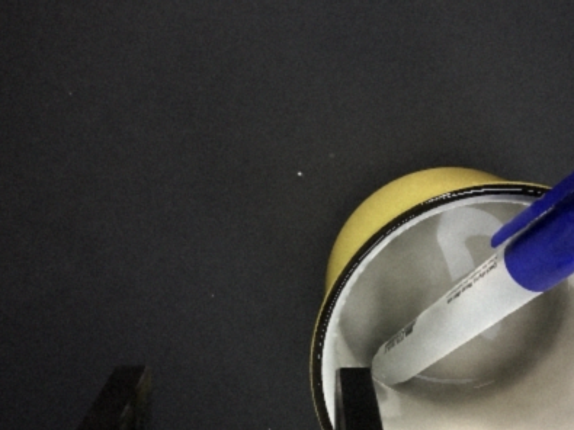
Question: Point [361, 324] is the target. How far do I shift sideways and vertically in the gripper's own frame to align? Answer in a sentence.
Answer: It's 0.031 m right and 0.023 m down.

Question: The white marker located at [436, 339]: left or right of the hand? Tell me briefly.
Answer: From what I can see, right.

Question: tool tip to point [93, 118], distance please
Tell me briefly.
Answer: Around 0.156 m to point [93, 118].

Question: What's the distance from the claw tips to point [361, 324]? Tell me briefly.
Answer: Around 0.129 m, I'd say.

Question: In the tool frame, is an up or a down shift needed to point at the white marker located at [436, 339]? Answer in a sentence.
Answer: You'd move down.

